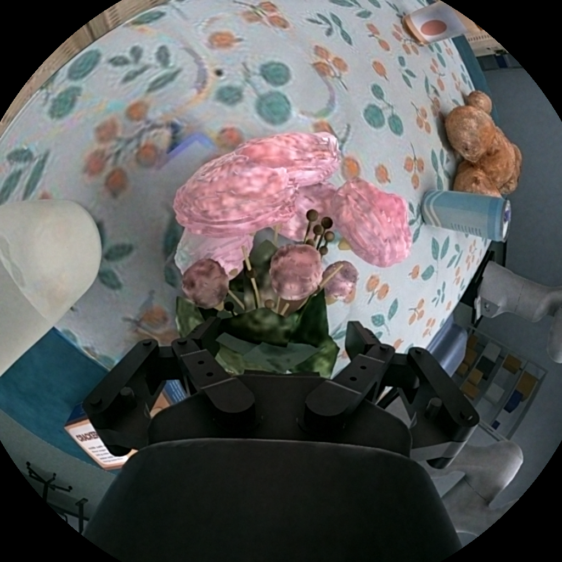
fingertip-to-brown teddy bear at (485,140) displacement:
Right: 29.8 cm, up: 23.0 cm and forward: 8.5 cm.
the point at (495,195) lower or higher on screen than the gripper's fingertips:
Higher.
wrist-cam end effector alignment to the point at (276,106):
Left: 0.7 cm and up: 18.4 cm.
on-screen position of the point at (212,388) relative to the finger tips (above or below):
Below.
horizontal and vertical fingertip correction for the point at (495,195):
Right: 32.9 cm and up: 15.1 cm.
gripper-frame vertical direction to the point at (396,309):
Down.
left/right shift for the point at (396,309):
Right: 17.2 cm.
